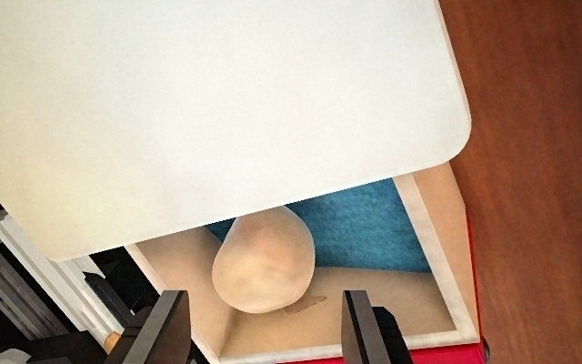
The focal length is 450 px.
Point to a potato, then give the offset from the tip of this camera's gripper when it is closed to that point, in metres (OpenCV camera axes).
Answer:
[252,271], offset (-0.007, -0.010, 0.030)

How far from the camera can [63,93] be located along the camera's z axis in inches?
4.79

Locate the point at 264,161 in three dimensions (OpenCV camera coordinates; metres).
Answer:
(-0.007, -0.005, 0.116)

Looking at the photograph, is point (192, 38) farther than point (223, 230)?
No

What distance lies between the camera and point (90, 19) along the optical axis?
0.108 m

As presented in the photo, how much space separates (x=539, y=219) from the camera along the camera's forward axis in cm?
21.4

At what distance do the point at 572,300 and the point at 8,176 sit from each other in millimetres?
258

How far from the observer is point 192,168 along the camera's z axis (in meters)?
0.123

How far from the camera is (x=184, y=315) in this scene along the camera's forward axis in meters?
0.137

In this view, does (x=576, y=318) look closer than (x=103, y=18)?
No

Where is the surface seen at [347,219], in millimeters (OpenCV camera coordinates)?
(23, 15, 184)

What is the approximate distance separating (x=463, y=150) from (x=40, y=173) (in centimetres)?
17.0

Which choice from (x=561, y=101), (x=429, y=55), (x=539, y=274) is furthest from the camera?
(x=539, y=274)

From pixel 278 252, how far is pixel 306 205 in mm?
33

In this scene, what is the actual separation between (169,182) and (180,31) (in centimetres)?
4.3

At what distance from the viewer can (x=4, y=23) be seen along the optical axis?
0.115 m

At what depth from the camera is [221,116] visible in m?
0.113

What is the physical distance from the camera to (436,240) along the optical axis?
135mm
